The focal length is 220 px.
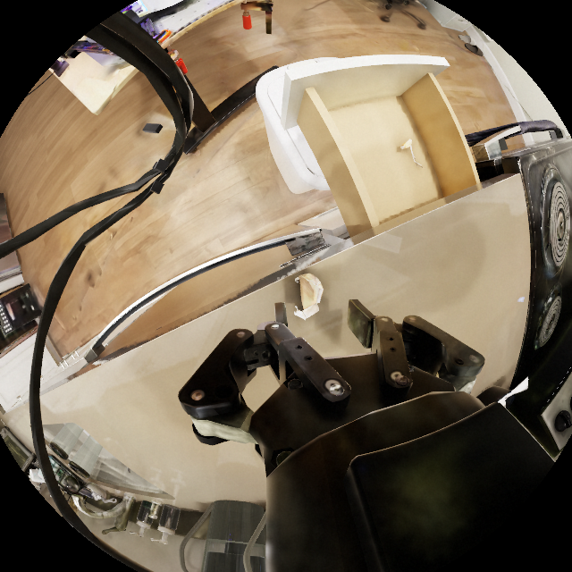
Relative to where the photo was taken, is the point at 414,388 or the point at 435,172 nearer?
the point at 414,388

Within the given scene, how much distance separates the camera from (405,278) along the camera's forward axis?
0.693 feet

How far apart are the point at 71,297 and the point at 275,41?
218.7 centimetres

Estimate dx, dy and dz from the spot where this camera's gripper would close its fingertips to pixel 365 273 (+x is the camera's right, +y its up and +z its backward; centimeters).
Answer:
(5.4, 3.1, -3.6)

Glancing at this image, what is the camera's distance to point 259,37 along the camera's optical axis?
705mm

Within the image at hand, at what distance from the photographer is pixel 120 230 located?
101.2cm

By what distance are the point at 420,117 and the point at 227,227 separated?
95.2 cm

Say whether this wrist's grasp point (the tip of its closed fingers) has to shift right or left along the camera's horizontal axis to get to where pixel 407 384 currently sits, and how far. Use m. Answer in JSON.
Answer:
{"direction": "right", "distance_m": 0.020}

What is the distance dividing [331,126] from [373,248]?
0.553 ft

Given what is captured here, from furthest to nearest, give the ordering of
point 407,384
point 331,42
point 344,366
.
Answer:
point 331,42 → point 344,366 → point 407,384

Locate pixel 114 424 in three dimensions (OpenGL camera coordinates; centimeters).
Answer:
(-32.0, -25.8, -26.9)

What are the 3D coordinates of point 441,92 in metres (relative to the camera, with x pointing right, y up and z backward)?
(0.259, 0.322, -0.200)

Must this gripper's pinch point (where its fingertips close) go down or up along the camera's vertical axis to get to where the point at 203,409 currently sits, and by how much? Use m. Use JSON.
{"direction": "down", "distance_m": 0.024}

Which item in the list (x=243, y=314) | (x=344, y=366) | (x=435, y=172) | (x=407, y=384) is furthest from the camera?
(x=435, y=172)

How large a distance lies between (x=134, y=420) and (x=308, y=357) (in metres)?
0.373

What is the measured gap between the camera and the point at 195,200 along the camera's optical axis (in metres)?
1.006

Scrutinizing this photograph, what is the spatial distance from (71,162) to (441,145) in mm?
1929

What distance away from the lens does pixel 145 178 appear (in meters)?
0.078

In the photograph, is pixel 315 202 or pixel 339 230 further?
pixel 315 202

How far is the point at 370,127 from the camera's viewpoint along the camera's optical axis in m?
0.312

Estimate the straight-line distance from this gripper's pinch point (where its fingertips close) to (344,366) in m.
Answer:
0.084

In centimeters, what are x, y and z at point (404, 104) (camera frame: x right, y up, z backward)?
(23.8, 36.5, -29.3)

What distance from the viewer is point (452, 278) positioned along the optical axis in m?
0.215

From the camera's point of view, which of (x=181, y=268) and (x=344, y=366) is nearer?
(x=344, y=366)

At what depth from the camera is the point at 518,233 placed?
7.93 inches

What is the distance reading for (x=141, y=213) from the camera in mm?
998

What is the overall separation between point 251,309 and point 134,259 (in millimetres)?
1215
